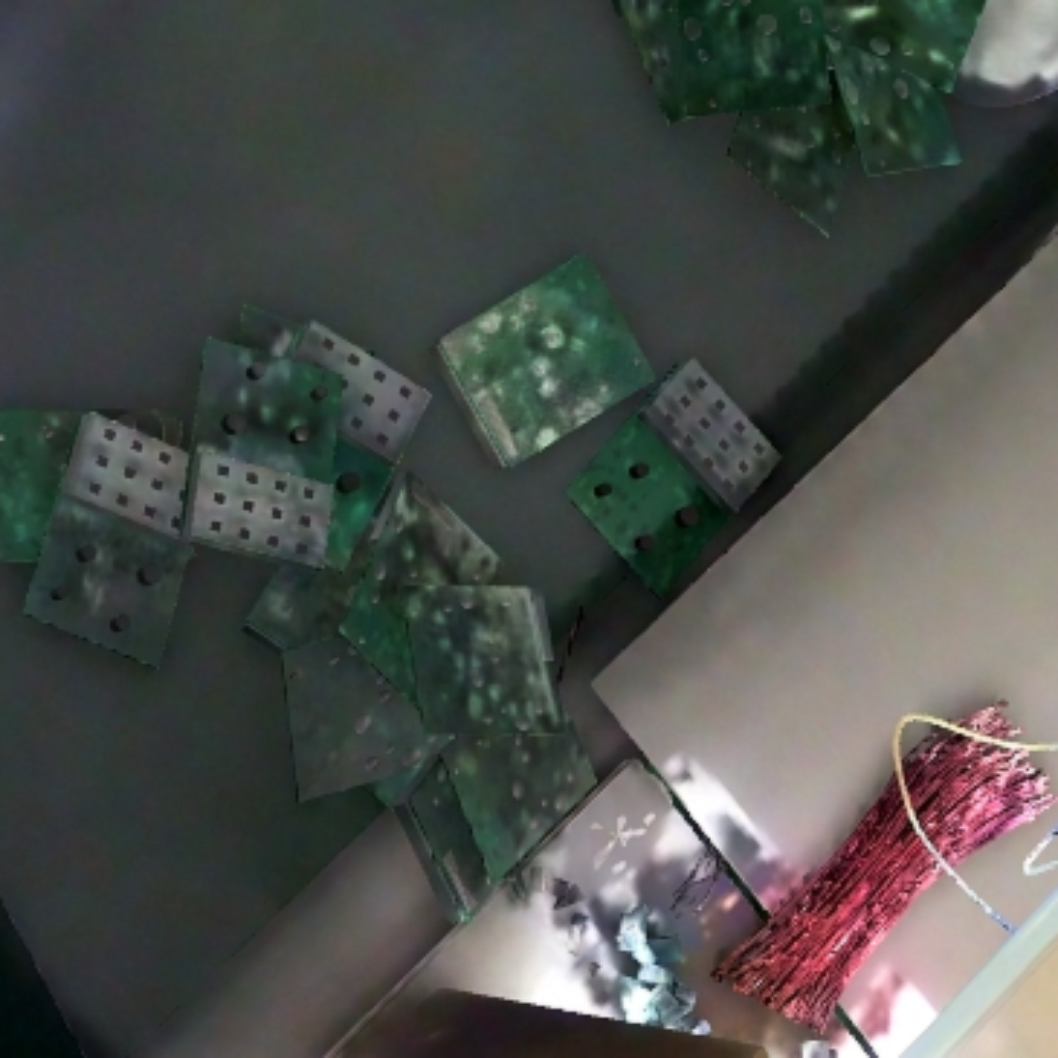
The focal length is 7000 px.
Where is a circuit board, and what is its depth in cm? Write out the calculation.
Pixel: (723, 453)
Endpoints: (619, 429), (724, 521)
Apparent span = √((724 - 619)² + (521 - 429)²) = 140 px
Actual span ≈ 5.6 cm
Distance = focal length × actual span / apparent span = 7000 × 5.6 / 140 = 280.0 cm
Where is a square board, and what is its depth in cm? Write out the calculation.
Pixel: (131, 589)
Endpoints: (88, 640), (149, 437)
Apparent span = √((149 - 88)² + (640 - 437)²) = 212 px
Actual span ≈ 7.9 cm
Distance = focal length × actual span / apparent span = 7000 × 7.9 / 212 = 260.8 cm
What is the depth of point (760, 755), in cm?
267.6
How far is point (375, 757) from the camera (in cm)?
258.0
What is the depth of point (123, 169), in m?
2.611
